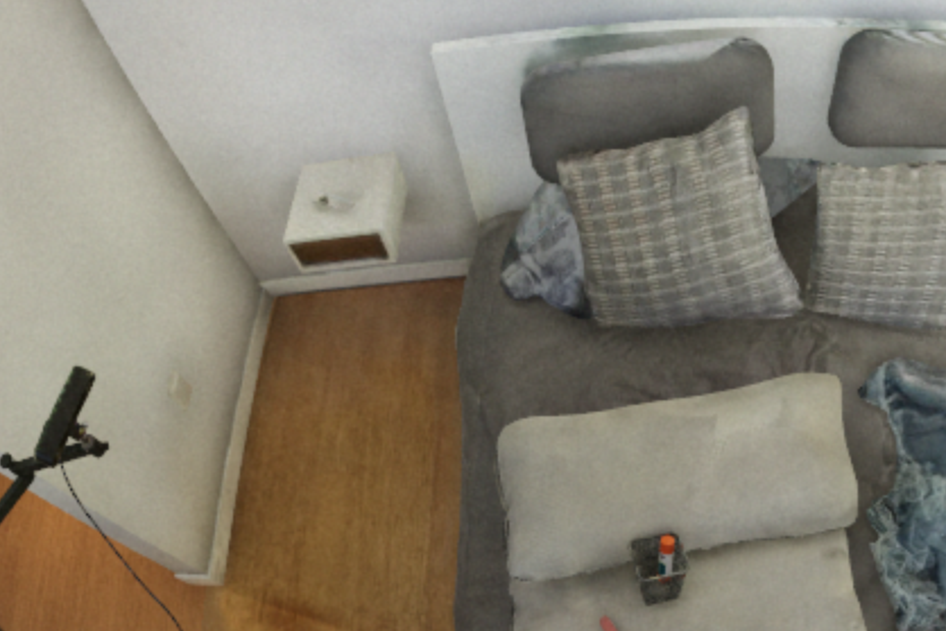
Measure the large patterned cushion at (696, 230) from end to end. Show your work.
Actual span ≈ 45.6 cm
Opposite edges: (584, 262), (769, 210)
Span in pixels = √((769 − 584)² + (262 − 210)²) = 192 px
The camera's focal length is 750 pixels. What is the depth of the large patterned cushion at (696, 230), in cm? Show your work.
Distance = focal length × actual span / span in pixels = 750 × 45.6 / 192 = 178.1 cm
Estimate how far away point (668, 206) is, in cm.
165.1
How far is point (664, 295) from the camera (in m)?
1.729
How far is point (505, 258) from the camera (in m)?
2.008
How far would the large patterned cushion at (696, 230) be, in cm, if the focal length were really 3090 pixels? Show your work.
Distance = focal length × actual span / span in pixels = 3090 × 45.6 / 192 = 733.9 cm
